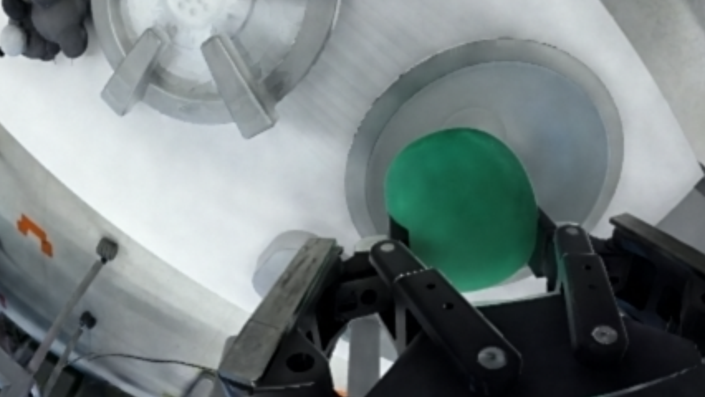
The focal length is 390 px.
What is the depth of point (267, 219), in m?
0.217
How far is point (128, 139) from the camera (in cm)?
18.9
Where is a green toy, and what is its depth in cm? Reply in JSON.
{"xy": [457, 192], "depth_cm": 12.8}
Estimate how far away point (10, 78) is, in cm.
16.3
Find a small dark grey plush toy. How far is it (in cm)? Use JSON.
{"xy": [57, 15], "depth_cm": 12.8}
